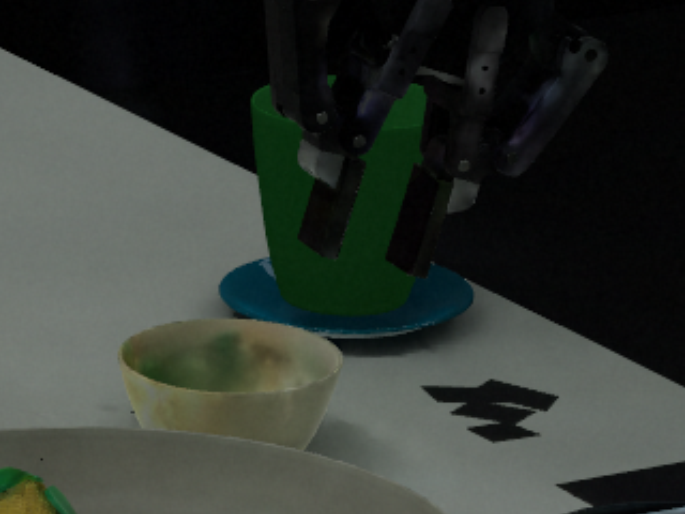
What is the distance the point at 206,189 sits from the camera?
2951mm

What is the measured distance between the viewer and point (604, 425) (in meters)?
2.691

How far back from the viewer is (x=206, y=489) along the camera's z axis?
2553mm

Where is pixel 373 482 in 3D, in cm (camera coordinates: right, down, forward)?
(1.1, 7.8, 252.1)

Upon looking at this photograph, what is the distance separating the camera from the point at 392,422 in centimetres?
268.5

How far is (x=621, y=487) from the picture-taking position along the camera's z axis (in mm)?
2626

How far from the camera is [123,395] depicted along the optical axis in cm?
270.5

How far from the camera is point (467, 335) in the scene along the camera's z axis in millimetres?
2785

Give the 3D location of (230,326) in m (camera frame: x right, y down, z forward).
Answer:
(-0.041, 0.026, 2.670)

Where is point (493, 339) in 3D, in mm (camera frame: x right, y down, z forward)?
(58, 32, 2781)

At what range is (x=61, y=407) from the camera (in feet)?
8.822

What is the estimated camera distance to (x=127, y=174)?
296.7cm
